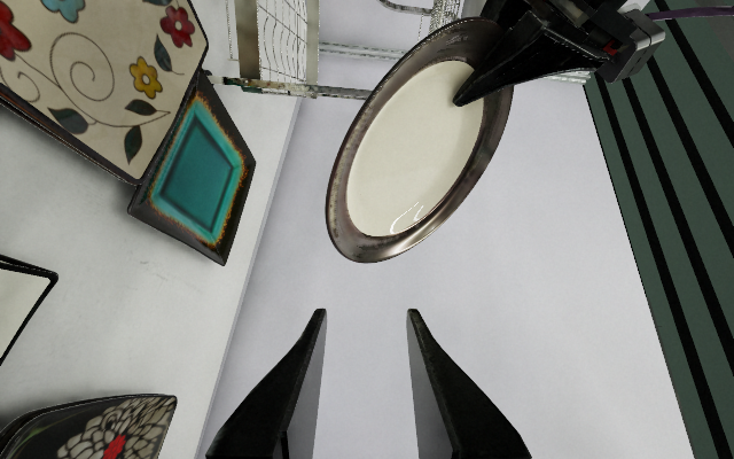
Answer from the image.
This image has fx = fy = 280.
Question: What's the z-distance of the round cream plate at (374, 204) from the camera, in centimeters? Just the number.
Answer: 27.4

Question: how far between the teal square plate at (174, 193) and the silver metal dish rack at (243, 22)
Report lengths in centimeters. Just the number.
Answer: 24.2

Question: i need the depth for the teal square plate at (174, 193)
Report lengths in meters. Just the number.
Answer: 0.343

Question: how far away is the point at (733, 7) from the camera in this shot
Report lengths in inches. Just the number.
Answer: 8.8

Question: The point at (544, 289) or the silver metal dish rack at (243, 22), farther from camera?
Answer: point at (544, 289)

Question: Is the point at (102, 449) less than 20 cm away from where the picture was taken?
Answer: No.

